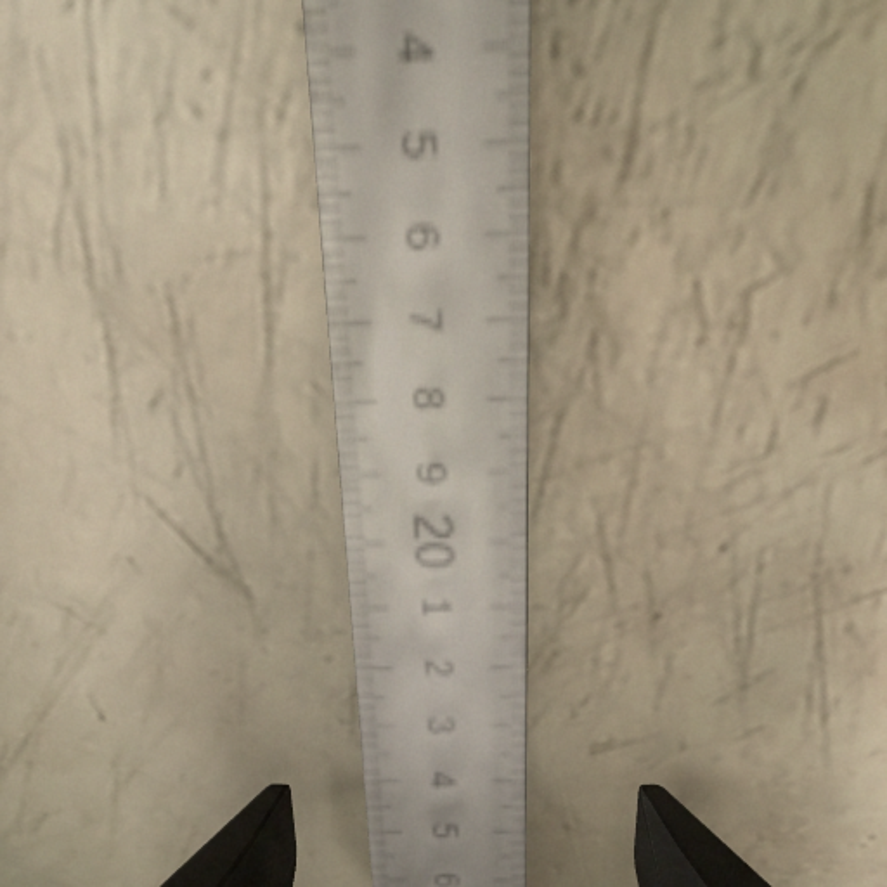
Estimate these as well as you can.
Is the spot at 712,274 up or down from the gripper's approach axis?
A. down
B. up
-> B
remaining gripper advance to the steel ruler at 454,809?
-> 7 millimetres.
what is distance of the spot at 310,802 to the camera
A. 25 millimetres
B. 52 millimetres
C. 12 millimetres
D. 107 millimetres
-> D
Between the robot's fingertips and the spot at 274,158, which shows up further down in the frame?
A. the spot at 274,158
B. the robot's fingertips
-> B
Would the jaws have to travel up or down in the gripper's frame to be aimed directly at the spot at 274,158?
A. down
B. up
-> B
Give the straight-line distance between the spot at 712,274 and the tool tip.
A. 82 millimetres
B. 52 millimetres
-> A
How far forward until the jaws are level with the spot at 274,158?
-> 7 millimetres.
